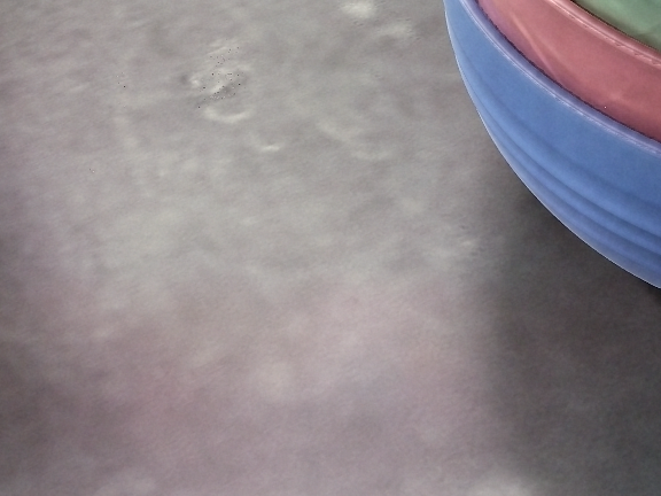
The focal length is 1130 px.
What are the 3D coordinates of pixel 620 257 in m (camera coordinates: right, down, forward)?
(0.052, 0.002, 0.201)

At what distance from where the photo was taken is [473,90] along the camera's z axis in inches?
8.08

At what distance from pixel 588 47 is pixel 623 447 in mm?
88

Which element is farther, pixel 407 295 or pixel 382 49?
pixel 382 49

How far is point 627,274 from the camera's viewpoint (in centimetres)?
24.3

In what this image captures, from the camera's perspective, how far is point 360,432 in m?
0.223

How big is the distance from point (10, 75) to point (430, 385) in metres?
0.145

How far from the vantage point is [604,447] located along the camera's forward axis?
21.7 centimetres

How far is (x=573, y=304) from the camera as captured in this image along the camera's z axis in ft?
0.784

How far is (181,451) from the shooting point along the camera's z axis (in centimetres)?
22.3

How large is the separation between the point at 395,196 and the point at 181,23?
86mm

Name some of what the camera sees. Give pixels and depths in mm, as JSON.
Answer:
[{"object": "blue bowl", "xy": [638, 211], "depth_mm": 180}]

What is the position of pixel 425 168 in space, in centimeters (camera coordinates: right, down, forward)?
(2.2, -1.9, 26.6)

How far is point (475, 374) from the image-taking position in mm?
230

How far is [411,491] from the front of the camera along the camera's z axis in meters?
0.214

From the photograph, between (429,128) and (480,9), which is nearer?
(480,9)
